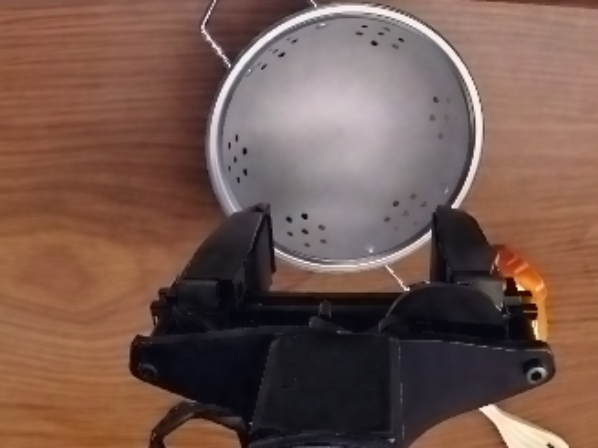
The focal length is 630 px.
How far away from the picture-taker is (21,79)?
22.7 cm

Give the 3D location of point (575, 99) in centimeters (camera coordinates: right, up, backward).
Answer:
(12.1, 5.4, -25.4)

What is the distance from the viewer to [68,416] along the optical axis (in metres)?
0.30

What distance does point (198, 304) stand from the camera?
155mm

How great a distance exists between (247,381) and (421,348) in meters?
0.04

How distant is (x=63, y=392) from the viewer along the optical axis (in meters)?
0.29

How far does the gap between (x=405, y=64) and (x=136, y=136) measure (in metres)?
0.11

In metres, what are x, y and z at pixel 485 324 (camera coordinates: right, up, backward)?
(0.043, -0.024, -0.142)

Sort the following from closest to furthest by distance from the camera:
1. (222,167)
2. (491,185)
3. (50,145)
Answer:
(222,167)
(50,145)
(491,185)

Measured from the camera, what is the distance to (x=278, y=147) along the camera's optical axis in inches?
9.27

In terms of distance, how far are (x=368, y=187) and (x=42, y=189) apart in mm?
134

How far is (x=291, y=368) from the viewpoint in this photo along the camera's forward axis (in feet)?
0.42

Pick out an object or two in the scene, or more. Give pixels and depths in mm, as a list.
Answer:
- silver colander [370, 149]: 242 mm
- wooden slotted spoon [522, 432]: 329 mm

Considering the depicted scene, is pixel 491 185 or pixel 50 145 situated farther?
pixel 491 185

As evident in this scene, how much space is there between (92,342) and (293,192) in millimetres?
123

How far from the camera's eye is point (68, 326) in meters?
0.27

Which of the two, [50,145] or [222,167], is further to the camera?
[50,145]

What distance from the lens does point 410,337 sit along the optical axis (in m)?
0.14
